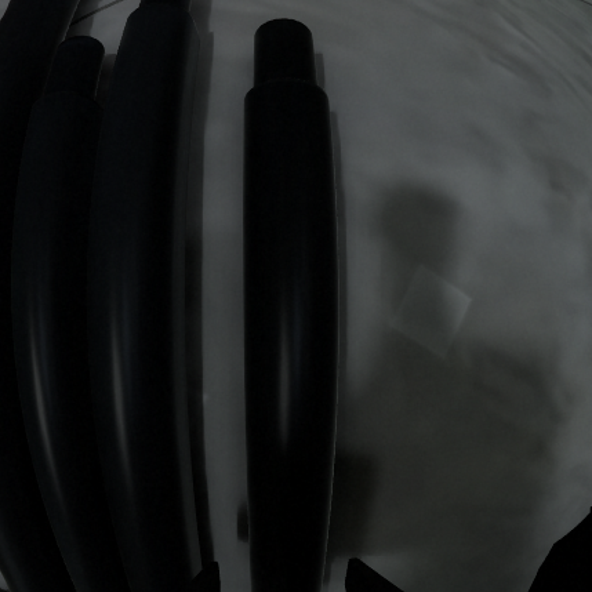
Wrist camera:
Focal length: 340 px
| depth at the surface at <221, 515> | 4 inches |
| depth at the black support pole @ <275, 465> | 3 inches |
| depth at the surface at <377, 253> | 5 inches |
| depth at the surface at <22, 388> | 3 inches |
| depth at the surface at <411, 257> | 5 inches |
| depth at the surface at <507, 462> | 5 inches |
